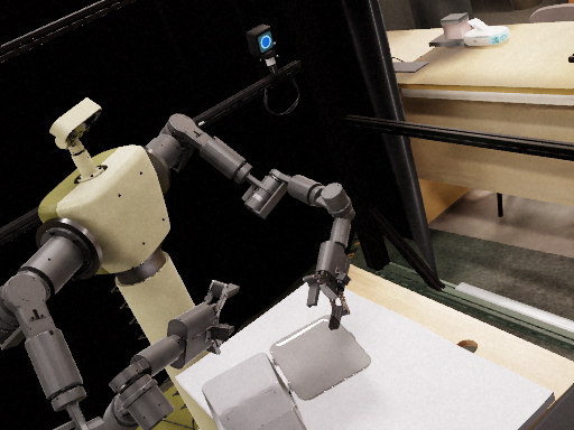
<question>Compare the spot at pixel (x=494, y=69) with the spot at pixel (x=394, y=221): which one is closer to the camera?
[A] the spot at pixel (x=494, y=69)
[B] the spot at pixel (x=394, y=221)</question>
<answer>[A]</answer>
<question>So how far away from us is the spot at pixel (x=466, y=244) in this picture?
[A] 16.8 feet
[B] 9.9 feet</question>
<answer>[B]</answer>
<question>distance camera the spot at pixel (x=80, y=85)
[A] 8.0 feet
[B] 34.9 feet
[C] 16.7 feet</question>
<answer>[A]</answer>
<question>For this image, determine the depth of the spot at pixel (x=507, y=62).
[A] 8.7 feet
[B] 4.3 feet
[C] 2.1 feet</question>
<answer>[A]</answer>
<question>From the camera, how far is the spot at pixel (x=192, y=258)?
[A] 1.1 feet
[B] 9.3 feet
[C] 4.5 feet
[D] 2.2 feet</question>
<answer>[B]</answer>
